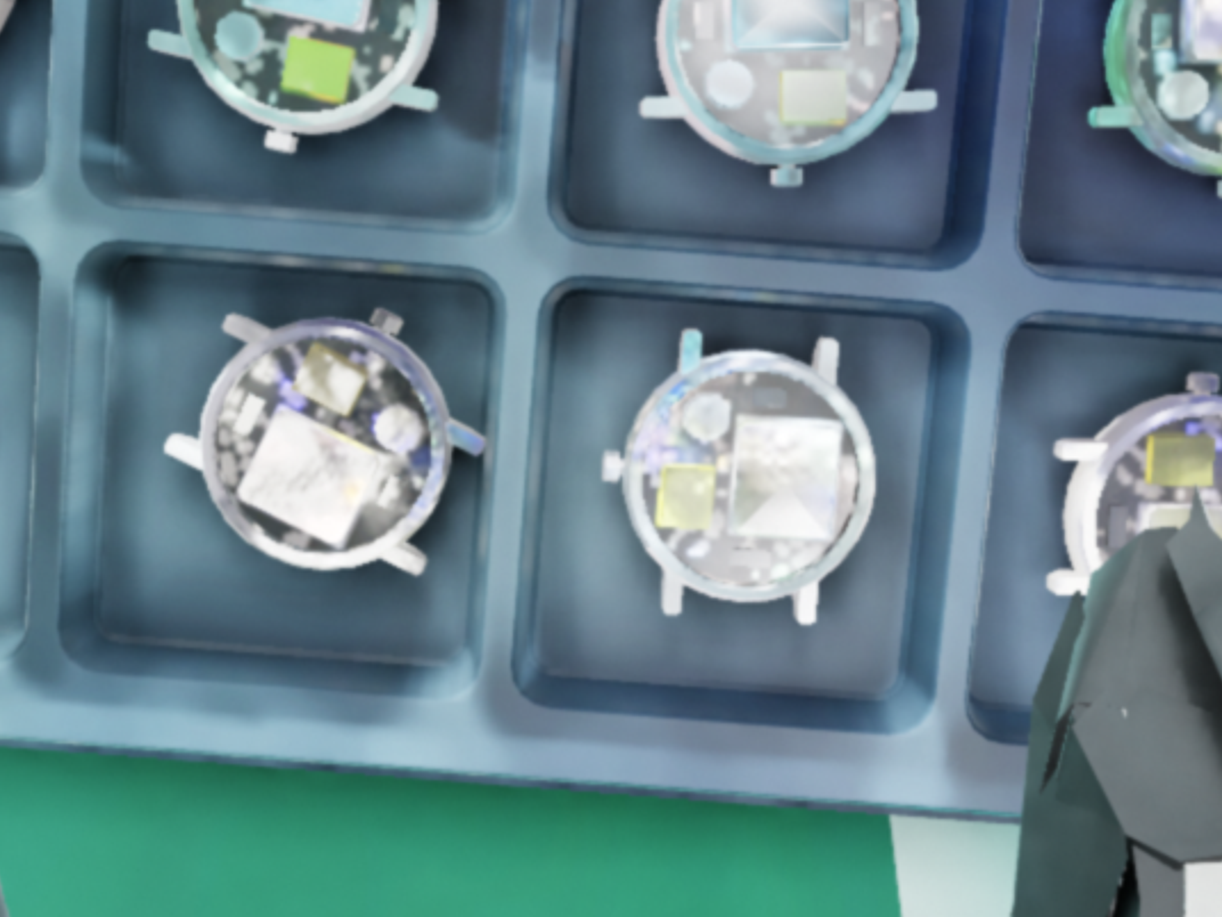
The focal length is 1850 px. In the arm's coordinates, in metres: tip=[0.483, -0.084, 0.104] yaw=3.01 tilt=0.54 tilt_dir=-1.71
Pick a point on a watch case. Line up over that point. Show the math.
Watch case: at (1204, 67)
Going straight down, the gripper lands at: (534, 410)
Offset right in the image ≈ 0.097 m
Offset up in the image ≈ 0.049 m
Image right, in the arm's axes = (cos(yaw), sin(yaw)) = (cos(3.01), sin(3.01)) = (-0.991, 0.131)
Image up, in the arm's axes = (-sin(yaw), cos(yaw)) = (-0.131, -0.991)
Move = offset right · image right + offset up · image up = 0.097 · (-0.991, 0.131) + 0.049 · (-0.131, -0.991) = (-0.103, -0.036) m
New position = tip + move = (0.483, -0.084) + (-0.103, -0.036) = (0.380, -0.120) m
Distance to move = √((-0.103)² + (-0.036)²) = 0.109 m
Lined up to begin with (within 0.02 m)? 0.109 ≥ 0.02, so no
